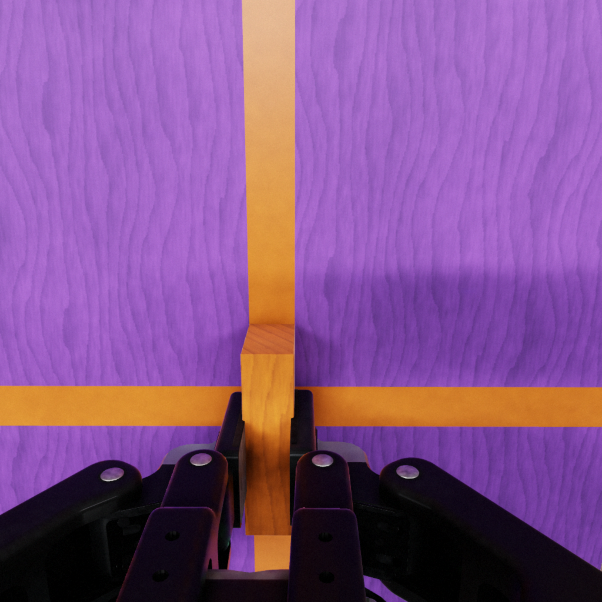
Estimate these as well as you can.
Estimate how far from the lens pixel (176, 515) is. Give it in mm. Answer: Around 97 mm.
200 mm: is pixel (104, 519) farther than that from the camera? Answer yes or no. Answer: no
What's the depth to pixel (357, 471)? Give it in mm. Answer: It's 125 mm away.
